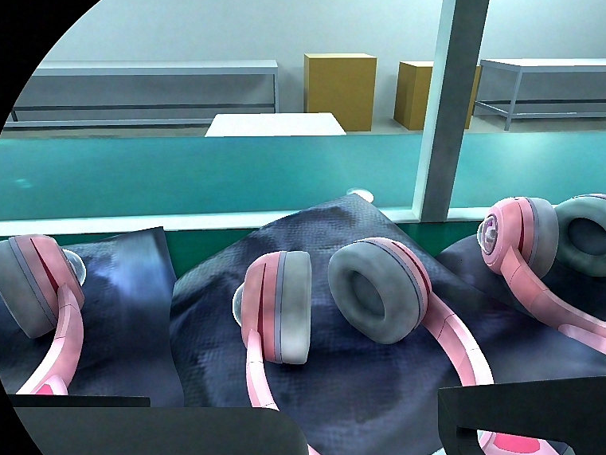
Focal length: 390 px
**Question:** Can you see whether the pink headphones at column 366, row 270 or the surface at column 494, row 428 is farther from the camera? Answer in JSON.
**Answer:** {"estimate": "pink headphones at column 366, row 270"}

**Question:** Is the surface at column 92, row 327 less than 70 cm away from where the picture was taken? Answer in JSON.
**Answer:** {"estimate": true}

**Question:** How far back is the surface at column 361, row 253 relative to the surface at column 495, row 419, as seen by the camera in cm? Round it. Answer in JSON.
**Answer:** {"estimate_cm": 23}

**Question:** Could you tell me how far apart the surface at column 154, row 266 and the pink headphones at column 366, row 270 really are in cm? Round it. Answer in JSON.
**Answer:** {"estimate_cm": 26}

**Question:** Which sits further from the lens, the surface at column 154, row 266 or the surface at column 16, row 360? Answer in JSON.
**Answer:** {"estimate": "surface at column 154, row 266"}

**Question:** camera to the surface at column 481, row 420 distance pls
Report lengths in cm. Round it. Answer in JSON.
**Answer:** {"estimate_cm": 9}

